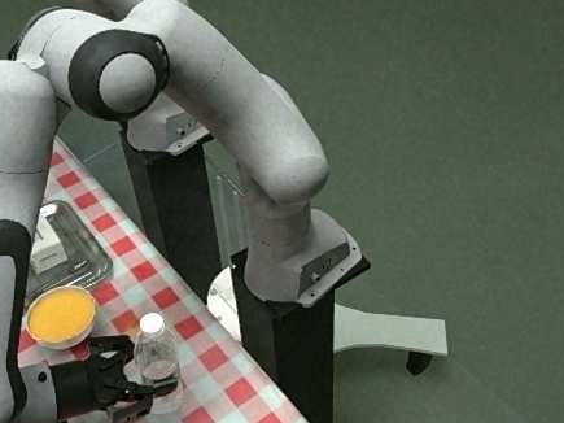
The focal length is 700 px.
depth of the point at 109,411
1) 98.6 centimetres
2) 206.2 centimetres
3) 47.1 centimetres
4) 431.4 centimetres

1

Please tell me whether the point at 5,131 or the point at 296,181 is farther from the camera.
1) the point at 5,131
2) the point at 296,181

2

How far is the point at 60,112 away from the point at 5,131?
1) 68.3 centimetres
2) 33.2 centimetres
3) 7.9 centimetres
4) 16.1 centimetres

3

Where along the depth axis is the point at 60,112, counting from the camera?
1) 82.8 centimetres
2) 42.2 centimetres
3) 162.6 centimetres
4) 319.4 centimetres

1

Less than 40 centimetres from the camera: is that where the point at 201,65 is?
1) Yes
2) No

2

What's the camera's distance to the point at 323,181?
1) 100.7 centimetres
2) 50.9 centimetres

1

